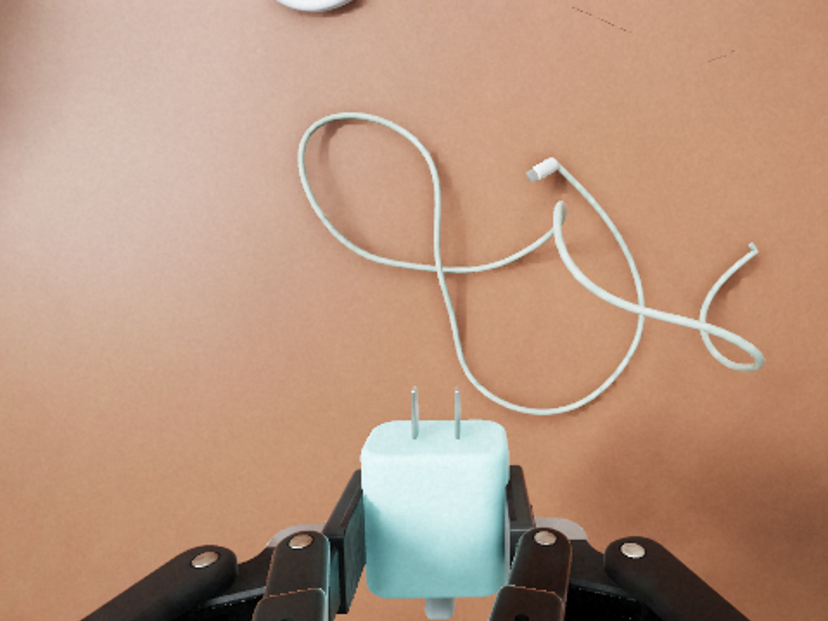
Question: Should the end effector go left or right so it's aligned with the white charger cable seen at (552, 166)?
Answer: right

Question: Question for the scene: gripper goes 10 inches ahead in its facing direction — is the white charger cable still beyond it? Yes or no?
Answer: no

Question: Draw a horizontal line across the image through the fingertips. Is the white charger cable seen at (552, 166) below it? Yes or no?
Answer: no

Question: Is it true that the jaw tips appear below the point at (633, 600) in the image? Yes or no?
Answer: no

